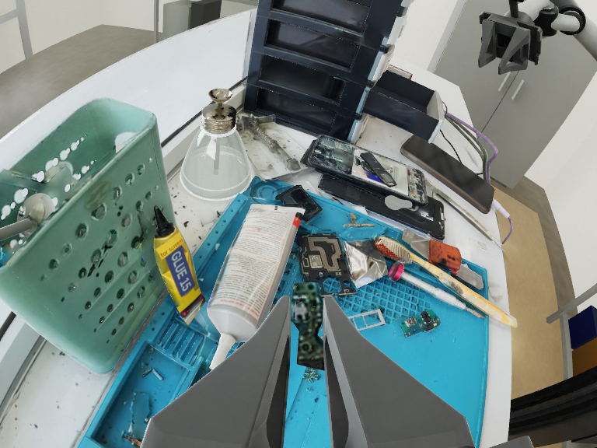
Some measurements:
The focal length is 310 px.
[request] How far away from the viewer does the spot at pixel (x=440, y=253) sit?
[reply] 30.9 centimetres
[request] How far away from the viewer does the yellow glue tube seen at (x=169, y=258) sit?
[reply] 19.6 centimetres
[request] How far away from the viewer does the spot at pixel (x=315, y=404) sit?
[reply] 20.4 centimetres
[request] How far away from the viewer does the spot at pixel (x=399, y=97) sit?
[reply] 44.5 centimetres
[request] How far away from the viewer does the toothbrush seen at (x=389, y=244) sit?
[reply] 29.7 centimetres
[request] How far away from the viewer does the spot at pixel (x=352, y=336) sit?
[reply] 7.8 centimetres
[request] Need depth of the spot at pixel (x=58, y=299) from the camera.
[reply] 11.9 centimetres
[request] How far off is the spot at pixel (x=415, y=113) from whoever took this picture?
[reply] 35.6 centimetres
